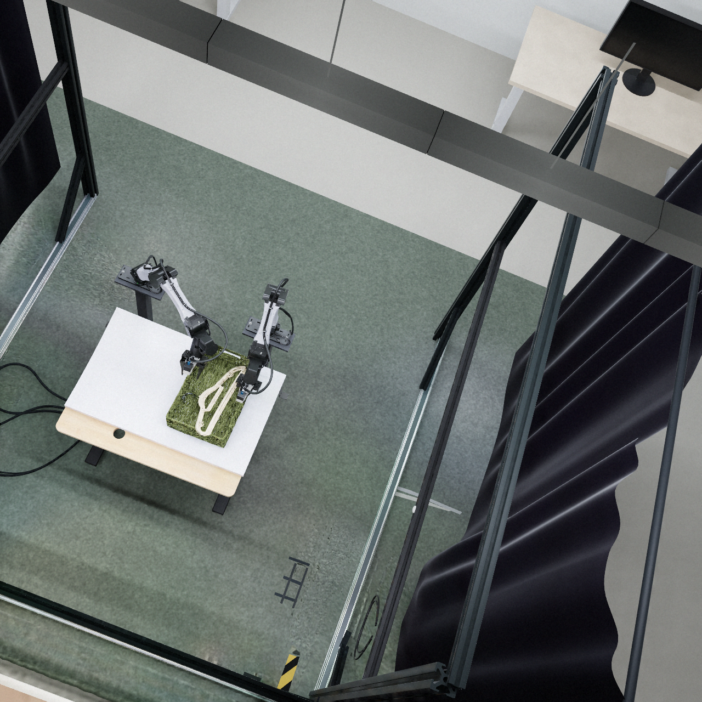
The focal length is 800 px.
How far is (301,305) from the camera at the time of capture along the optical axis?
451.2cm

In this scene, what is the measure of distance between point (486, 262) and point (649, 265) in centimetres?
89.0

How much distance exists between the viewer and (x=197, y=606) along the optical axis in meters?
3.743

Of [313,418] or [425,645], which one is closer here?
[425,645]

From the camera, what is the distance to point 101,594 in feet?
12.094

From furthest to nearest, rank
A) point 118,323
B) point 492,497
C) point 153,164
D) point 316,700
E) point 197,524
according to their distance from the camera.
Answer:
point 153,164 > point 197,524 > point 118,323 > point 316,700 > point 492,497

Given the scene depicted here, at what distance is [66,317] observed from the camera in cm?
421.8

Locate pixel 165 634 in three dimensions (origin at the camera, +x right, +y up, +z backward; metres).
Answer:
(-0.846, -1.290, -3.666)

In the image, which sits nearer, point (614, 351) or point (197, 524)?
point (614, 351)

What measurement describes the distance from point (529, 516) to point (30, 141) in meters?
3.125

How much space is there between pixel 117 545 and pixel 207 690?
77.8cm

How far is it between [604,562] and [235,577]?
2244 millimetres

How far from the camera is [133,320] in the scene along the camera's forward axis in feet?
11.730

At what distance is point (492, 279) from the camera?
3534mm

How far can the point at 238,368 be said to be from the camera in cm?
354.8

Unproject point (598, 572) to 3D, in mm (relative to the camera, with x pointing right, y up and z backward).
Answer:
(618, -553, -2011)

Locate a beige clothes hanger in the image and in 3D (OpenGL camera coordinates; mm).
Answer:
[205, 432], at (-587, -331, -3246)

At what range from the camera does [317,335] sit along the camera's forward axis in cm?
445.0
